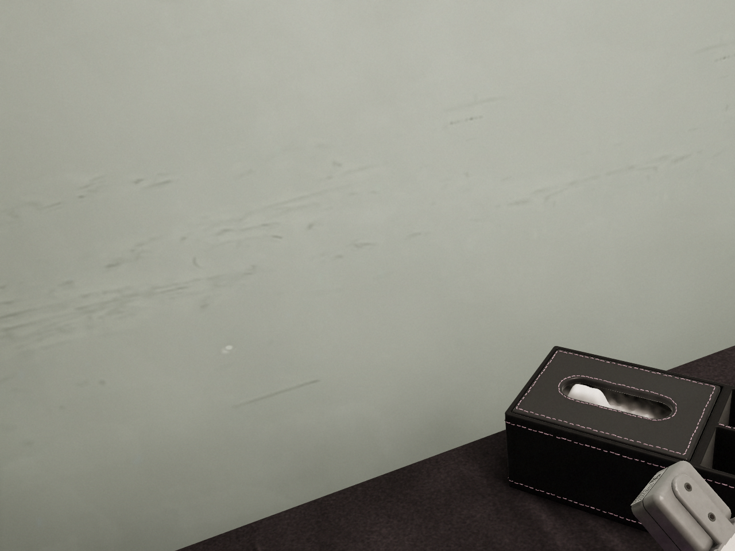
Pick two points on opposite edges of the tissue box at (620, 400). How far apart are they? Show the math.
Actual span ≈ 16.4 cm
Endpoints: (537, 377), (705, 424)
Span in the image = √((705 - 537)² + (424 - 377)²) = 174 px
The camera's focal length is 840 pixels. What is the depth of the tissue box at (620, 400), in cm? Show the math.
Distance = focal length · actual span / span in the image = 840 · 16.4 / 174 = 79.2 cm
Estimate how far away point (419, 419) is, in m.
1.221
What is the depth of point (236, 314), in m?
1.047
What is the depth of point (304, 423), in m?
1.153
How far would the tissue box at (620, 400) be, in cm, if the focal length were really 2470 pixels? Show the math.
Distance = focal length · actual span / span in the image = 2470 · 16.4 / 174 = 232.8 cm
